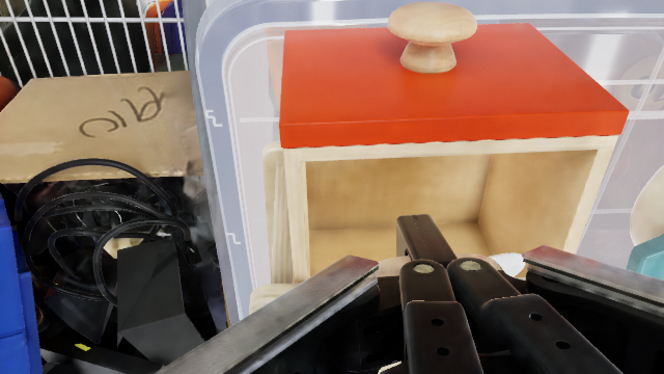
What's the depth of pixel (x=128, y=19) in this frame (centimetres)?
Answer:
57.5
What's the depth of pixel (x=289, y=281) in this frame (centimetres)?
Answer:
20.9
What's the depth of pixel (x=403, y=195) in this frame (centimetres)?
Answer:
28.8
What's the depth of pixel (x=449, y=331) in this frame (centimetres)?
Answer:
9.5
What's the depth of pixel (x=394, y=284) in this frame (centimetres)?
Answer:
13.1
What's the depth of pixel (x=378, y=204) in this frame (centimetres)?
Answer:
29.0
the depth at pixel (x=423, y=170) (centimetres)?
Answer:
27.8
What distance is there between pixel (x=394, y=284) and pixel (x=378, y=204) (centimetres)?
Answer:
16.0
